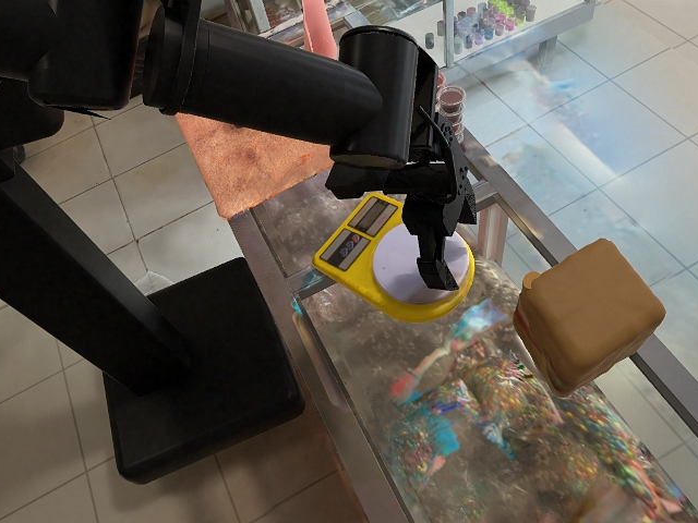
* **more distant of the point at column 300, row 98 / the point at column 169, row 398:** The point at column 169, row 398.
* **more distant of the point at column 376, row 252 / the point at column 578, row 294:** The point at column 376, row 252.
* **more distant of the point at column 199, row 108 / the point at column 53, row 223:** The point at column 53, row 223.
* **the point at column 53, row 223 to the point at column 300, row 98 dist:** 87.7 centimetres.
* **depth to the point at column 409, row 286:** 83.8 centimetres.
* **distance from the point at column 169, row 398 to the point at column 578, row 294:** 133.3 centimetres.
